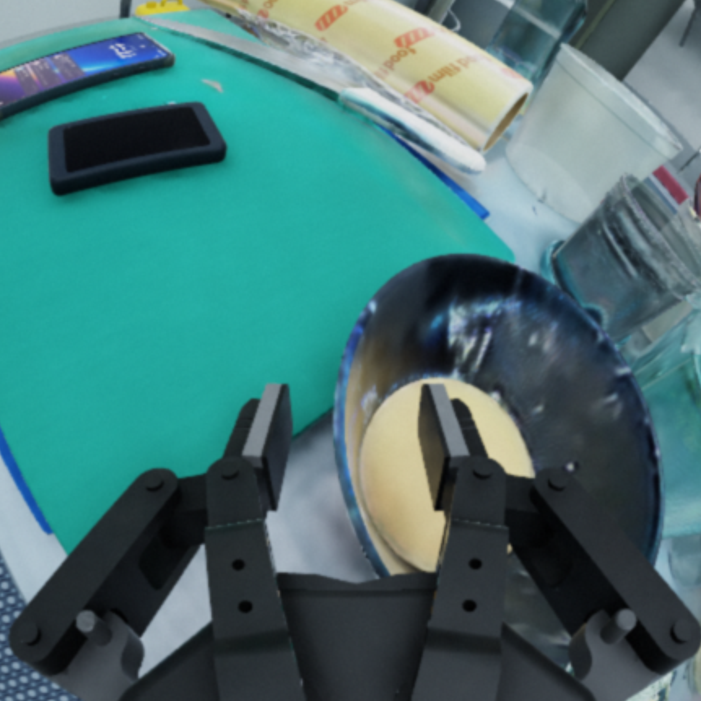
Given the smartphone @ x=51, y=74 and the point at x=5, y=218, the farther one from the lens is the smartphone @ x=51, y=74.
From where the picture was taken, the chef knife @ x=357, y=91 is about thirty centimetres away.
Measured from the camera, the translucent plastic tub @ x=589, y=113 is thirty centimetres away.
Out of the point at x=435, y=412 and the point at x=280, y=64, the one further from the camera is the point at x=280, y=64.
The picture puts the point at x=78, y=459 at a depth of thirteen centimetres.
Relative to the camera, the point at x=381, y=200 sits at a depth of twenty-six centimetres.
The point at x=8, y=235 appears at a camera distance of sixteen centimetres.
